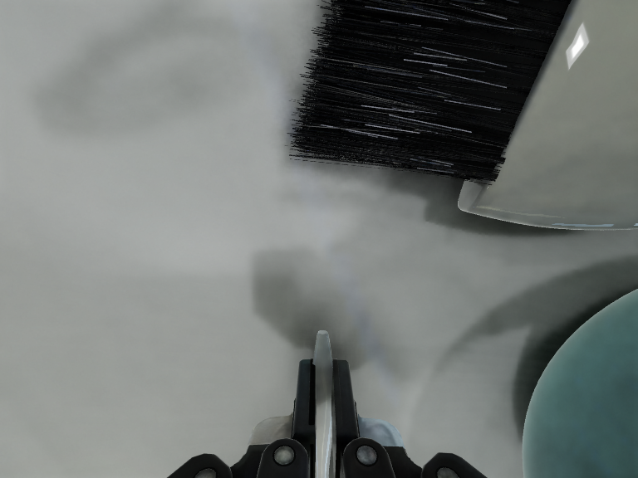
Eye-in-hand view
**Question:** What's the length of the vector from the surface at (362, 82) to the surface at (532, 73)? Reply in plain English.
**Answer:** Best guess: 5 cm.

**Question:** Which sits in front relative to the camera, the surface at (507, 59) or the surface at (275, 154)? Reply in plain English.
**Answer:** That's the surface at (507, 59).

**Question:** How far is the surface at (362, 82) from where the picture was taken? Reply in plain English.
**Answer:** 9 cm or so.

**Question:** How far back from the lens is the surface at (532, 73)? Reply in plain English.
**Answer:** It's roughly 8 cm from the lens.

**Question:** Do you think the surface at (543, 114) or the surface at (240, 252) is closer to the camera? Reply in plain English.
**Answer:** The surface at (543, 114), it seems.

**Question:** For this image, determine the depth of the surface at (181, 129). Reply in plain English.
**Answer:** Around 11 cm.

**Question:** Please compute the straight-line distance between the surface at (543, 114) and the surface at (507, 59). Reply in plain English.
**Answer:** It's about 2 cm.

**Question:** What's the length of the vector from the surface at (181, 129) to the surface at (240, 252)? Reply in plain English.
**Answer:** ~5 cm

